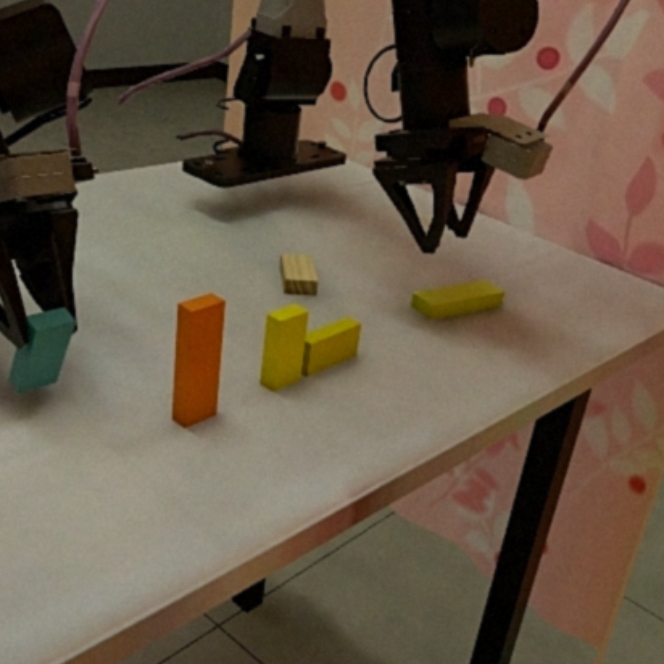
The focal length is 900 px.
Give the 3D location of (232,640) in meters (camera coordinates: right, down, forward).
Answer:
(-0.156, 0.487, 1.426)

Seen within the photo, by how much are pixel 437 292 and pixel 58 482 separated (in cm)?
40.7

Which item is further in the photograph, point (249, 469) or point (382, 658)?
point (382, 658)

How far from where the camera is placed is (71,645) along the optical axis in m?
0.44

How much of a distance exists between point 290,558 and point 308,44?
1.884 feet

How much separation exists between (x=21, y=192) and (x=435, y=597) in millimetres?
1233

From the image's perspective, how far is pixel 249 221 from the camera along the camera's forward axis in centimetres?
96.8

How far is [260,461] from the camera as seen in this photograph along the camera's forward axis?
0.59 meters

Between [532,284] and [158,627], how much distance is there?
56.8 cm

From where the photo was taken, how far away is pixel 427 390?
69.6 centimetres

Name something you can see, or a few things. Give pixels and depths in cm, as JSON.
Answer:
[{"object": "orange block", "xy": [203, 361], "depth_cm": 59.5}, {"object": "striped wooden block", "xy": [305, 276], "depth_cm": 82.1}, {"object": "teal block", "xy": [50, 347], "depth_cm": 59.2}, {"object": "long yellow block", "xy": [439, 303], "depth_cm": 80.7}]

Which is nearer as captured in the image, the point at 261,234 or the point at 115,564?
the point at 115,564

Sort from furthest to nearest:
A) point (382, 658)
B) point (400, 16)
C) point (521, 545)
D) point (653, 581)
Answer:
1. point (653, 581)
2. point (382, 658)
3. point (521, 545)
4. point (400, 16)

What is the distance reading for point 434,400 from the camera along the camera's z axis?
0.68m

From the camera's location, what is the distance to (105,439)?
58.8cm

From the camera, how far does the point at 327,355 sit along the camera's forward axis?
69.9 centimetres

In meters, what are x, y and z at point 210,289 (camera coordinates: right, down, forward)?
(-0.109, -0.038, 0.807)

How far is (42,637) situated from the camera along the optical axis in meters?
0.44
